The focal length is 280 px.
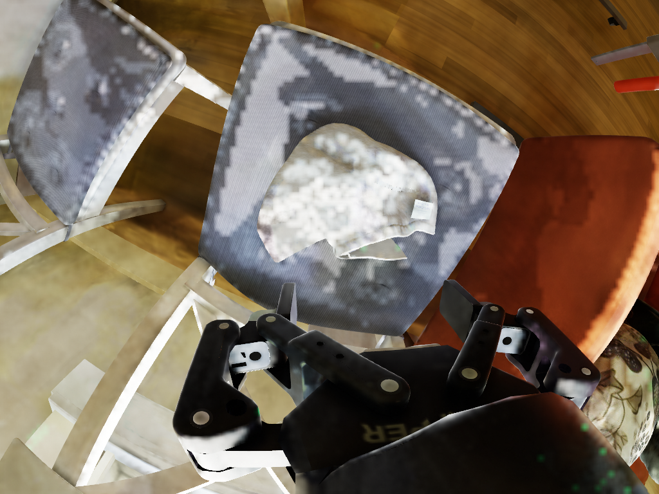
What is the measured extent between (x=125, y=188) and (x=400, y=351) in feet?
3.503

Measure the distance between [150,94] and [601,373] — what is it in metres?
0.955

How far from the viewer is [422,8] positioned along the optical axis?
687 millimetres

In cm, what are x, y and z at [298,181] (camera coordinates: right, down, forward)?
(-3.3, -6.9, 29.1)

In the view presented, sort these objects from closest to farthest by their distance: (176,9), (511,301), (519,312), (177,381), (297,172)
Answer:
1. (519,312)
2. (297,172)
3. (511,301)
4. (177,381)
5. (176,9)

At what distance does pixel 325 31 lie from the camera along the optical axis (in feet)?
2.340

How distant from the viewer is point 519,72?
2.430ft

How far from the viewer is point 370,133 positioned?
0.359 m

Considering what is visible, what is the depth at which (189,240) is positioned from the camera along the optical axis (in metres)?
0.870

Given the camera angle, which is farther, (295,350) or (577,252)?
(577,252)

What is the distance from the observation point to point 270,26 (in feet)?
1.026

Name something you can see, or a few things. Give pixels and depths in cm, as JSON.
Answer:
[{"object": "crumpled cloth", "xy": [321, 176], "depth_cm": 28.6}]

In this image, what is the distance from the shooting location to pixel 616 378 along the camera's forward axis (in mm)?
294

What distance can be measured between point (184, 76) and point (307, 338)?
0.498 metres

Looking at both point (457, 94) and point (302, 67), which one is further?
point (457, 94)

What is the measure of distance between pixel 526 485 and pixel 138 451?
0.490 metres

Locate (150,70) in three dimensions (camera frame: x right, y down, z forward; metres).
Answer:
(-0.278, -0.274, 0.320)

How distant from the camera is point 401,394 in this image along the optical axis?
6.5cm
